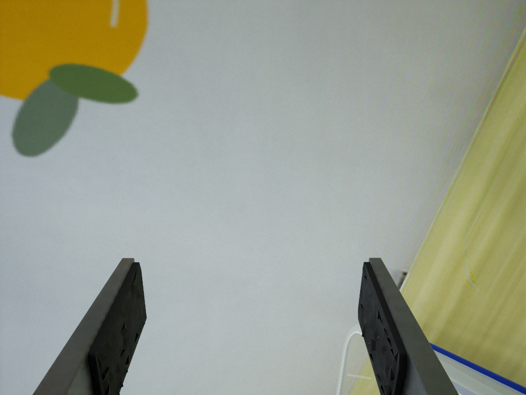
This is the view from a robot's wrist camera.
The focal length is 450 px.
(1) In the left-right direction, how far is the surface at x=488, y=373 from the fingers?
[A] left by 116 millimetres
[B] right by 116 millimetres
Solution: [B] right by 116 millimetres
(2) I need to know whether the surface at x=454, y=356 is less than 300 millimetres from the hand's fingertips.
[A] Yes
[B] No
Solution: [A] Yes
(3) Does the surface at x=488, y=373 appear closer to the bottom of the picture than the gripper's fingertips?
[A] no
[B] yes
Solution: [B] yes
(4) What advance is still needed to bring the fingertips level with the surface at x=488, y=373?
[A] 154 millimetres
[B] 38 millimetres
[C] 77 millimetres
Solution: [B] 38 millimetres
